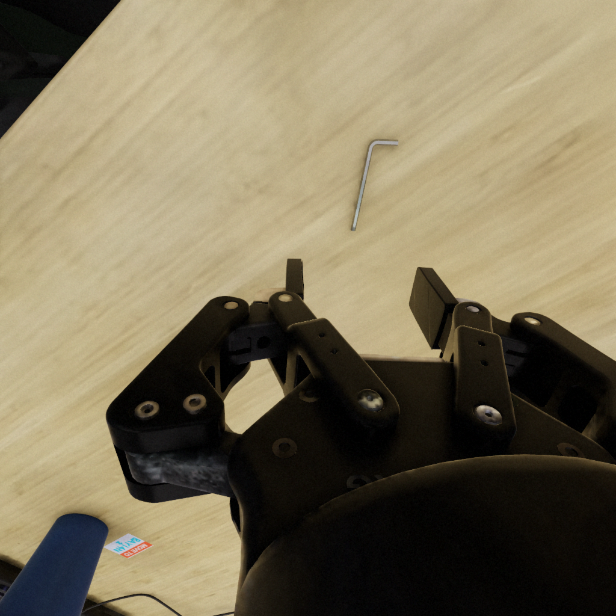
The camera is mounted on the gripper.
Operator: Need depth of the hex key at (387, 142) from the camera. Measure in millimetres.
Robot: 207
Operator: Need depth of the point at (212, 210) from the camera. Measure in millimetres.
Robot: 229
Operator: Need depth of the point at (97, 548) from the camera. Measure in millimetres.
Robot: 397
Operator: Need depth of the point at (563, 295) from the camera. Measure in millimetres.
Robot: 266
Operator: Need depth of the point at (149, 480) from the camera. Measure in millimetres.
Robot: 79
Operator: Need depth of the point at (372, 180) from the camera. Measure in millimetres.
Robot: 221
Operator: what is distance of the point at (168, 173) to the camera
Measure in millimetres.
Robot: 217
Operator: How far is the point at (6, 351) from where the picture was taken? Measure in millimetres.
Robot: 286
